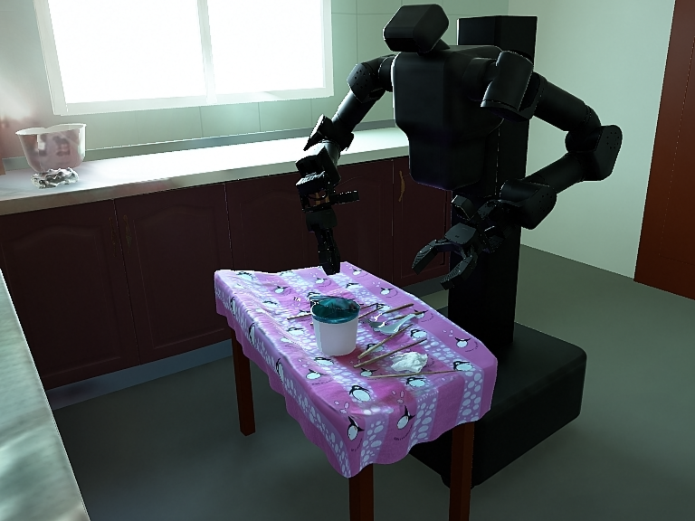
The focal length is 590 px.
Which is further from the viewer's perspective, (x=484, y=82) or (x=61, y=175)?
(x=61, y=175)

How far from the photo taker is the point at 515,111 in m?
1.377

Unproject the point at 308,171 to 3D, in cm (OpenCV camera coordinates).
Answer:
(-11.4, -25.8, 171.8)

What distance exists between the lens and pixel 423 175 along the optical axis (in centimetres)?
166.1

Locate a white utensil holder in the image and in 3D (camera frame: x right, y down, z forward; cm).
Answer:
(324,310), at (-5.5, 12.0, 142.2)

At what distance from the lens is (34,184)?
6.812ft

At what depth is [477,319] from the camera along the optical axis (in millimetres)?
1867

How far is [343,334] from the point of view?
145.1 cm

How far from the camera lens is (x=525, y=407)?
1721 mm

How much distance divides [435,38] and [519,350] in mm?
1030

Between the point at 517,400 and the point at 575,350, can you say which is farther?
the point at 575,350

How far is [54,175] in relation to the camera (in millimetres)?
2094

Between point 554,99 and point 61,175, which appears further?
point 61,175

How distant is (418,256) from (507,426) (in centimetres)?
59.5

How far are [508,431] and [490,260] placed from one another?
0.501 meters

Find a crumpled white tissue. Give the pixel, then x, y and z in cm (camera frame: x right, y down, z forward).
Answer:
(409, 361), at (14.8, 24.1, 141.5)

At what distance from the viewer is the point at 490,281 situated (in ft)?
6.003

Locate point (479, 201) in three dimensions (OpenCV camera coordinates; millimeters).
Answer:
(389, -175, 1752)

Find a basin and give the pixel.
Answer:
(51, 154)

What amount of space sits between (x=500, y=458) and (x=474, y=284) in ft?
1.689
